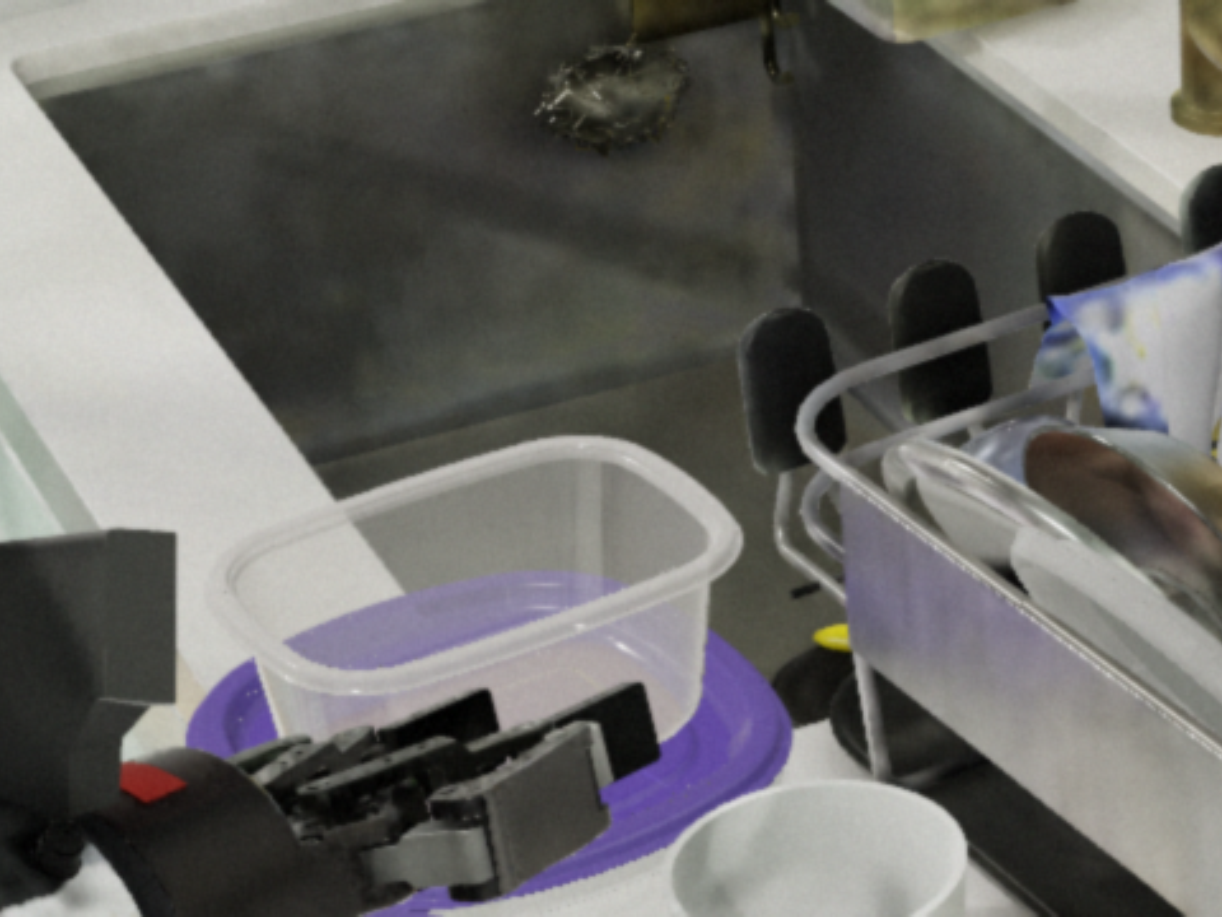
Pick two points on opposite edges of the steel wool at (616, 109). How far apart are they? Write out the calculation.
Physical size ≈ 5.1 cm
Opposite edges: (610, 45), (621, 147)
Apparent size = √((621 − 610)² + (147 − 45)²) = 103 px
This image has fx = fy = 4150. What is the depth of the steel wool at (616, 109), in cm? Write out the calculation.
Distance = focal length × physical size ÷ apparent size = 4150 × 5.1 ÷ 103 = 205.5 cm
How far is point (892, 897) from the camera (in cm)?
120.4
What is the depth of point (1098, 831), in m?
1.206
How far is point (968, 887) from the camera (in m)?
1.311
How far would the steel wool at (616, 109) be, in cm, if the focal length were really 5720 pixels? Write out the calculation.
Distance = focal length × physical size ÷ apparent size = 5720 × 5.1 ÷ 103 = 283.2 cm
